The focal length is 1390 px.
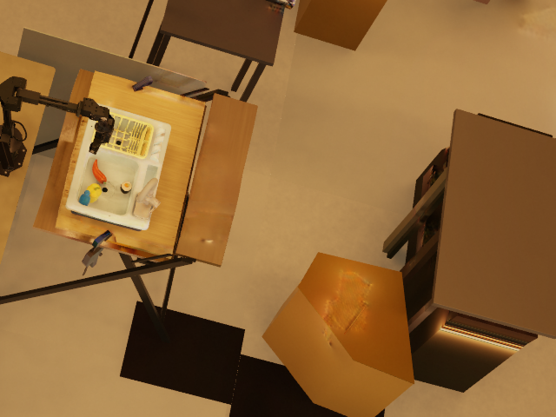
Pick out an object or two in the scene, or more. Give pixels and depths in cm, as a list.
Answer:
- toy faucet (147,202): 434.3 cm
- yellow dish rack (144,140): 445.4 cm

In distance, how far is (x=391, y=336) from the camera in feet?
15.72

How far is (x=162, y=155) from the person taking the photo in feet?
14.62

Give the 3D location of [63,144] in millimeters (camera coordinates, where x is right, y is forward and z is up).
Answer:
(-689, 4481, 206)

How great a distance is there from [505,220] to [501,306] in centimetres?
33.0

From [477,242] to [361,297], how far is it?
1.448 ft

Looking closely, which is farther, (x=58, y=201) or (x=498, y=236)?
(x=498, y=236)

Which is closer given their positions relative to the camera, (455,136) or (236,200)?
(236,200)

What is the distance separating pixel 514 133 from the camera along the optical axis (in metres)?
5.05

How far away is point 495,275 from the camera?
476.9cm

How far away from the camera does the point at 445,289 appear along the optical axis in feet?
15.39

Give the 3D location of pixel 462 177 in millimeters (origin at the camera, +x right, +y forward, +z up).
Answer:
(650, 4901, 109)

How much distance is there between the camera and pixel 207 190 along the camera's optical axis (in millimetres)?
4452

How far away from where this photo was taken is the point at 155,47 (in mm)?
5439

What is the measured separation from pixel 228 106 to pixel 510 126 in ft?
3.62

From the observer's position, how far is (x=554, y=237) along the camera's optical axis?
4.90 metres

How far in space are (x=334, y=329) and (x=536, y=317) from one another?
27.11 inches
